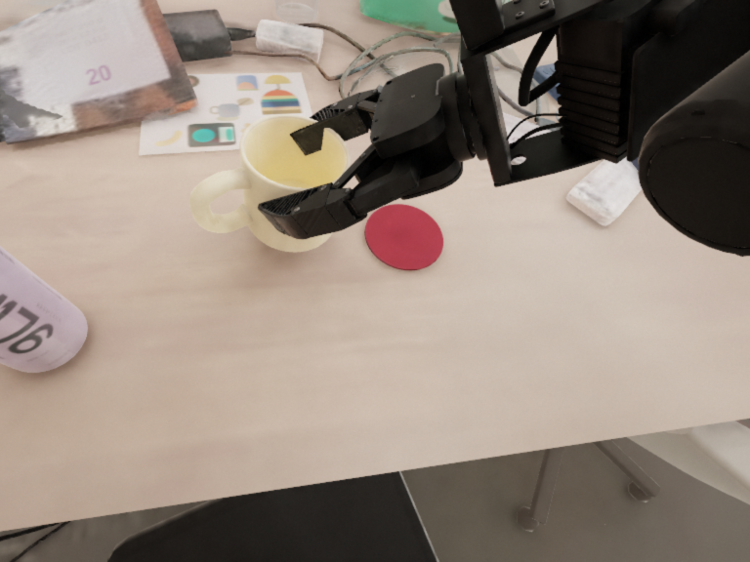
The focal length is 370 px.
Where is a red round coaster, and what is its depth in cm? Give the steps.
Location: (401, 240)
Endpoints: (365, 237), (443, 237)
Apparent size = 443 − 365 = 78 px
Physical size ≈ 9.1 cm
Distance = focal length × physical size ÷ apparent size = 370 × 9.1 ÷ 78 = 43.2 cm
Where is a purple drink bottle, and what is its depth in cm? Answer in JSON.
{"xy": [36, 321], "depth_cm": 26.0}
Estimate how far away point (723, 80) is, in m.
0.139
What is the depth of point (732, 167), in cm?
13.5
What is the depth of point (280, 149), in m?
0.356
